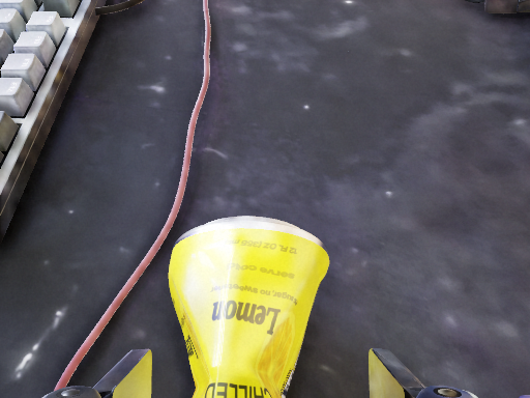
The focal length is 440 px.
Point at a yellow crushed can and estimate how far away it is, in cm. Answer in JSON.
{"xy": [246, 344], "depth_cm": 13.2}
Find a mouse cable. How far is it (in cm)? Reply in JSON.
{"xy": [63, 384], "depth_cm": 18.2}
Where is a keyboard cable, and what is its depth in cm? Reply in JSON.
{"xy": [97, 10], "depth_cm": 29.8}
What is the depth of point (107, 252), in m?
0.221
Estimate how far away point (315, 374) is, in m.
0.200
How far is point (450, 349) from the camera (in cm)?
21.4
